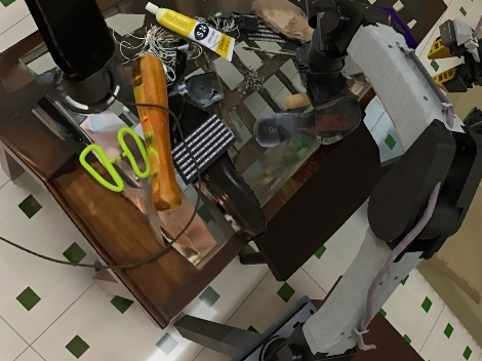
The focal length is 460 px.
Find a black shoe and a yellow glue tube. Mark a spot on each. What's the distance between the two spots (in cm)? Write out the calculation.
Black shoe: at (193, 124), depth ≈ 72.5 cm
Yellow glue tube: at (198, 36), depth ≈ 76.5 cm
Gap in the image plane ≈ 14.7 cm
Depth gap = 76.5 − 72.5 = 4.0 cm
Straight-line distance = √(gap in the image plane² + depth gap²) = √(14.7² + 4.0²) = 15.2 cm
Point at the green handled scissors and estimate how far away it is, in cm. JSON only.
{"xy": [117, 174], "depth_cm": 66.4}
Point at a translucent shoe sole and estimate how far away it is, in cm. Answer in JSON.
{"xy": [267, 137], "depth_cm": 76.1}
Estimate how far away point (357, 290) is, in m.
0.475
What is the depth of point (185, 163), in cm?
69.0
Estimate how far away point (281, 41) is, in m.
0.837
